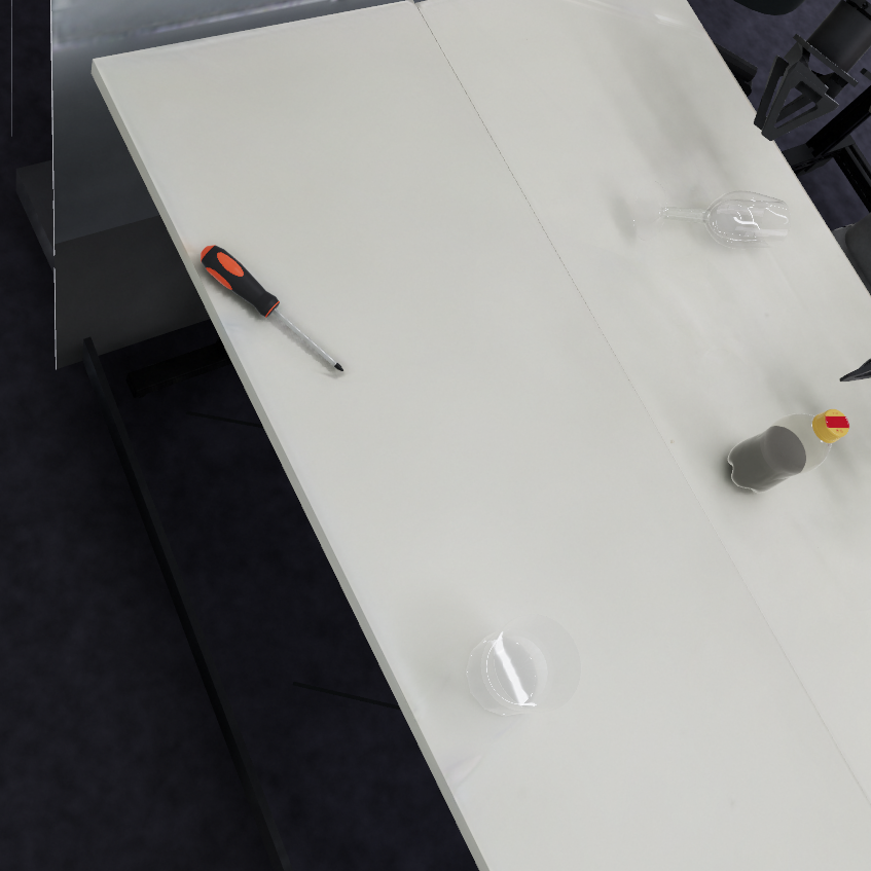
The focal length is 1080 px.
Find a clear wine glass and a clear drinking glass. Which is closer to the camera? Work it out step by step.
Clear wine glass: pixel (758, 231), depth ≈ 125.6 cm
Clear drinking glass: pixel (527, 645), depth ≈ 98.8 cm
Compare the depths: 98.8 < 125.6
Closer to the camera: clear drinking glass
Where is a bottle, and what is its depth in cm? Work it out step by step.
Pixel: (795, 439)
Opposite edges: (766, 429), (794, 476)
Size in the image = √((794 − 766)² + (476 − 429)²) = 55 px
True size ≈ 5.4 cm
Depth = focal length × true size / size in the image = 1080 × 5.4 / 55 = 106.0 cm
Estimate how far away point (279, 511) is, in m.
1.787
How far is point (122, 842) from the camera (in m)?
1.526
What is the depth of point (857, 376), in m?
1.134
